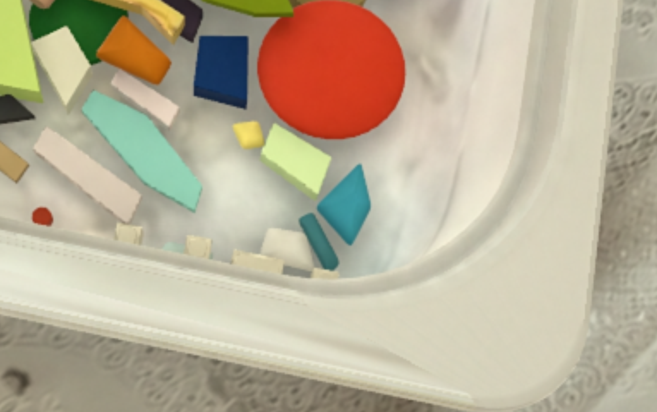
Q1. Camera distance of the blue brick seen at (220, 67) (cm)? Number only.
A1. 35.4

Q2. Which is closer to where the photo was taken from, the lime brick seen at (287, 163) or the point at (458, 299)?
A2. point at (458, 299)

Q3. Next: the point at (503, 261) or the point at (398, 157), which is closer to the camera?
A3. point at (503, 261)

